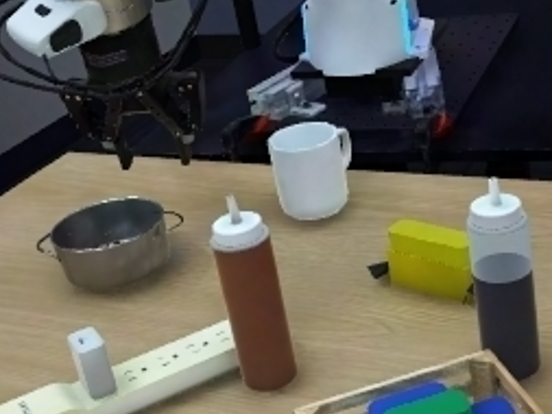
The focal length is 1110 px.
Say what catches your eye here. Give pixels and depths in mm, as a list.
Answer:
- squeeze bottle [260, 323]: 915 mm
- white mug [324, 188]: 1205 mm
- white power strip [40, 408]: 929 mm

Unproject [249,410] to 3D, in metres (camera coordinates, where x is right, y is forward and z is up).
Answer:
(-0.022, 0.929, -0.170)

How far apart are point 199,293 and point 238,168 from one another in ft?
1.000

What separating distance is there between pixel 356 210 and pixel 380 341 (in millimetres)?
275

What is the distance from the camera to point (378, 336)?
993 millimetres

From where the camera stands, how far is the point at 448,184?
1.253 m

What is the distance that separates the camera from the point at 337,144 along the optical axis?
1.205 m

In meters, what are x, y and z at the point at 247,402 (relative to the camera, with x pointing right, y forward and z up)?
(-0.024, 0.941, -0.165)

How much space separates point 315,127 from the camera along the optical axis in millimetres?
1249

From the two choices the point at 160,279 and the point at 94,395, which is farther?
the point at 160,279

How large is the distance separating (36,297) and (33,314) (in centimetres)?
3.7

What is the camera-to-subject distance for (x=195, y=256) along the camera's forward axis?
3.955ft

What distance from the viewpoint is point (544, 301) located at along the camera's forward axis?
39.09 inches

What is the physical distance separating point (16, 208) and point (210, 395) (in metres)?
0.545

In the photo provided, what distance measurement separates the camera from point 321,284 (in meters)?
1.099

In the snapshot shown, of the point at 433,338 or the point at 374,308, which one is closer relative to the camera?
the point at 433,338

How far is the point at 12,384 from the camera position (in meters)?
1.038

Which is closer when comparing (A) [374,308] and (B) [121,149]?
(A) [374,308]
